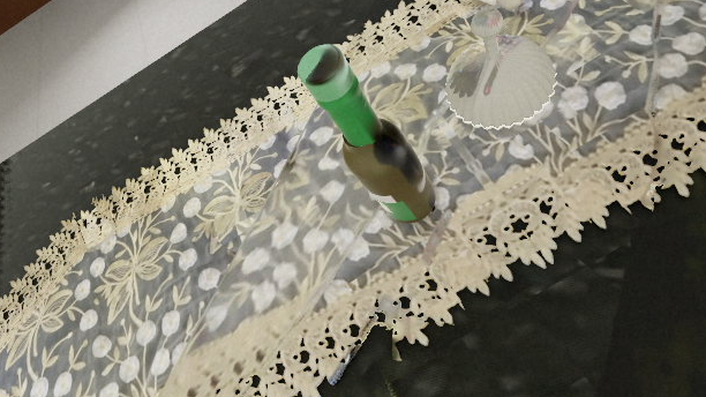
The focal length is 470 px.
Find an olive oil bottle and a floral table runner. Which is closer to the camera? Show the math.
Olive oil bottle: at (378, 156), depth ≈ 35.9 cm
Floral table runner: at (312, 229), depth ≈ 50.4 cm
Comparison: 35.9 < 50.4
Closer: olive oil bottle
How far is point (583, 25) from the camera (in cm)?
50.1
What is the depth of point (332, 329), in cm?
44.1
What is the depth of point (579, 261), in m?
0.393
